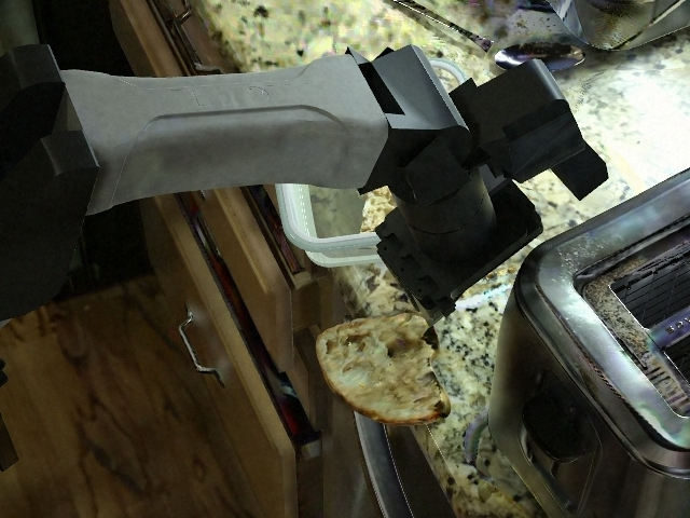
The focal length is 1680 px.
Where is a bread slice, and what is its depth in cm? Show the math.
Position in the image: (402, 343)
Opposite edges: (327, 383), (431, 363)
Size in pixels = √((431 − 327)² + (383 − 363)²) = 106 px
True size ≈ 7.7 cm
Depth = focal length × true size ÷ size in pixels = 1680 × 7.7 ÷ 106 = 122.0 cm
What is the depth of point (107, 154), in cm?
86.4
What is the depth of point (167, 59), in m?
1.653
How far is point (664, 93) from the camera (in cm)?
137.2
